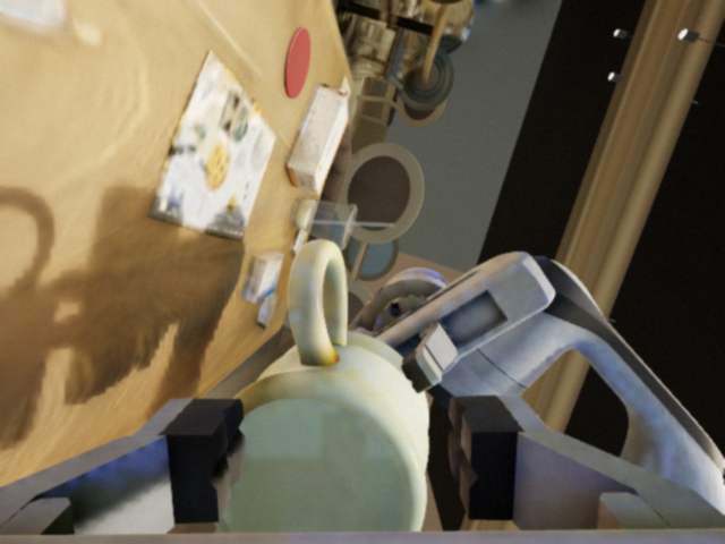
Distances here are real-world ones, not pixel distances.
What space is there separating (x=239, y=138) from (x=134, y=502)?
42.7cm

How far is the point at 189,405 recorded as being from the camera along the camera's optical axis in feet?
0.263

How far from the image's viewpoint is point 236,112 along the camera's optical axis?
409 mm

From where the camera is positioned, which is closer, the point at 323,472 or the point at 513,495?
the point at 513,495

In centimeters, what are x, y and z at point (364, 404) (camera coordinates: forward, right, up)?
(15.5, 0.1, -5.3)

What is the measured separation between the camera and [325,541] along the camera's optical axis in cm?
3.6

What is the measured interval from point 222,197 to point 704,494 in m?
0.536

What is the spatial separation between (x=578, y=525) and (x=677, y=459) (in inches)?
15.13

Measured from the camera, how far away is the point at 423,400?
21.7 centimetres

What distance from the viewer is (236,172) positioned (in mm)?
455

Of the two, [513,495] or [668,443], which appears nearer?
[513,495]

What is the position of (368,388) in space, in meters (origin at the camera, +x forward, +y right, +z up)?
(0.169, 0.003, -0.051)

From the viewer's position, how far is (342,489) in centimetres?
15.9

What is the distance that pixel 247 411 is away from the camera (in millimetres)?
163

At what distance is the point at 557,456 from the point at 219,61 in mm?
395

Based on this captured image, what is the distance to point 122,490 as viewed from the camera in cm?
6.3

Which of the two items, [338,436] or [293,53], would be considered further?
[293,53]
